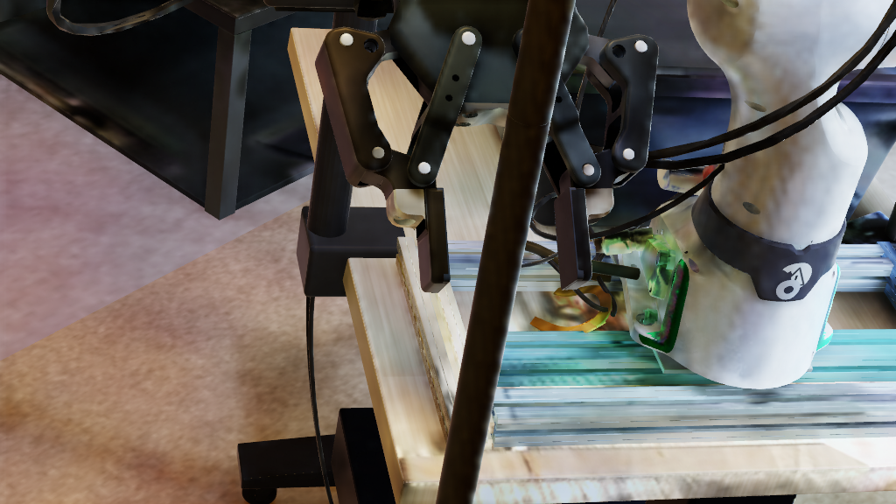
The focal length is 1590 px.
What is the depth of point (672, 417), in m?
1.325
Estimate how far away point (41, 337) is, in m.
2.430
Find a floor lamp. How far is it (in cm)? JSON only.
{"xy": [458, 485], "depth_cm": 65.9}
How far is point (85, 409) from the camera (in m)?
2.315
